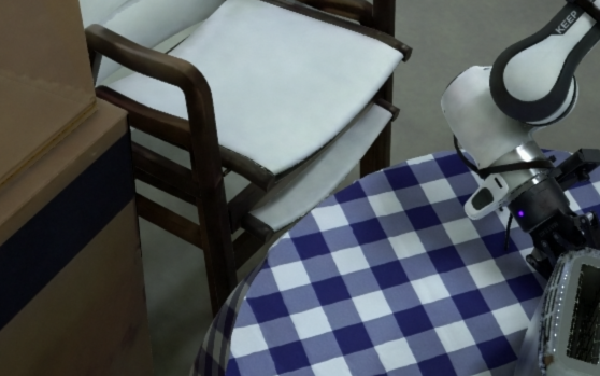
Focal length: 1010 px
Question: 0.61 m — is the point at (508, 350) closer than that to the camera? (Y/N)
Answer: N.

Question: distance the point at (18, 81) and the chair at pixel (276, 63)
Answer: 0.67 m.

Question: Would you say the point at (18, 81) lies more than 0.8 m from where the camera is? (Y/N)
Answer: Y.

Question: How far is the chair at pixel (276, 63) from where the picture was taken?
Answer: 1.97 m.

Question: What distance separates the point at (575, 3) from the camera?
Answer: 1.24 m.

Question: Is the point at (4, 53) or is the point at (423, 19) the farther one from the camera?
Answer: The point at (423, 19).

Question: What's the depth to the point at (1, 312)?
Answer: 1.48 m.

